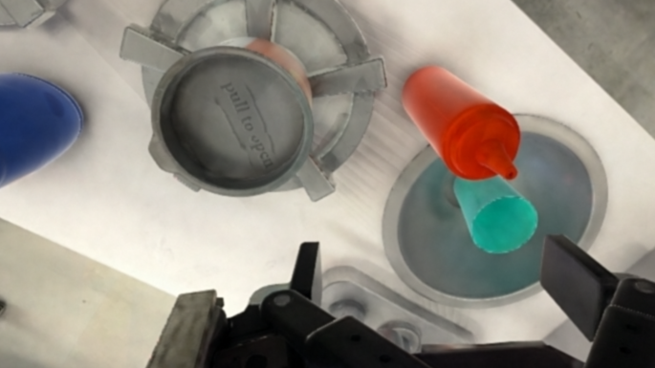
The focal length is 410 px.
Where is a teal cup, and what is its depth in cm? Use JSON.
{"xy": [493, 197], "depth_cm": 28.8}
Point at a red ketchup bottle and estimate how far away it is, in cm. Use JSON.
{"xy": [438, 89], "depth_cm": 20.7}
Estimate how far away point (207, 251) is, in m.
0.297
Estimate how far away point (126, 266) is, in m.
0.298
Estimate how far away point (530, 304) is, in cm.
34.4
